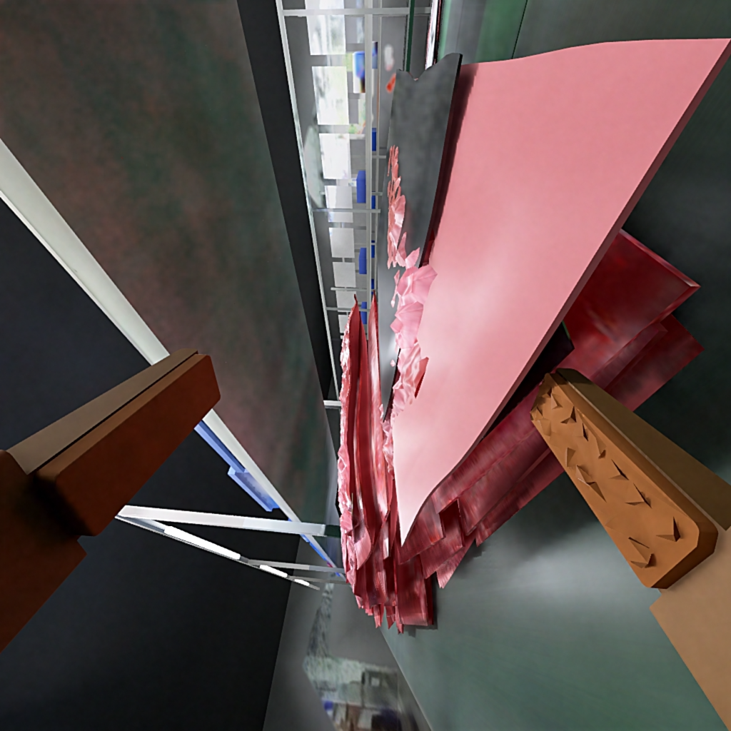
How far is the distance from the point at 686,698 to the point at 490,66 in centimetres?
16.6

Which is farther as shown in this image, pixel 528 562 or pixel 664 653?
pixel 528 562

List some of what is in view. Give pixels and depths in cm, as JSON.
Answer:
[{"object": "flat pink sheet", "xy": [594, 111], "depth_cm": 4.1}, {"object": "pinkish-red padded pouch", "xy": [410, 373], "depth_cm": 14.2}]

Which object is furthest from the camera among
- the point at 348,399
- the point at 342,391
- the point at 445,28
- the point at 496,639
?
the point at 445,28

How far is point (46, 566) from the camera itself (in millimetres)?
37

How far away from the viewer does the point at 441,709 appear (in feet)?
0.932

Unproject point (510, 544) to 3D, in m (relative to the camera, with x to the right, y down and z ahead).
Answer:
(0.080, 0.099, 0.161)

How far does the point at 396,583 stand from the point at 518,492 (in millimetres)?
265

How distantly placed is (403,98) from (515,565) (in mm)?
297

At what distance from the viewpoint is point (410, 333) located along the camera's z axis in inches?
5.67

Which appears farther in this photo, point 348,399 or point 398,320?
point 348,399

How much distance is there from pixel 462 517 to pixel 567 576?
10.8 centimetres

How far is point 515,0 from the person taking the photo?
0.195 m

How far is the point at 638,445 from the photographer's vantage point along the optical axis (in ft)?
0.135

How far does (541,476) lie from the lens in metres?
0.131

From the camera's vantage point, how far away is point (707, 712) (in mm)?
64

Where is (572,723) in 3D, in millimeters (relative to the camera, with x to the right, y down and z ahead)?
(75, 131, 105)

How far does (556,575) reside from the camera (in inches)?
4.68
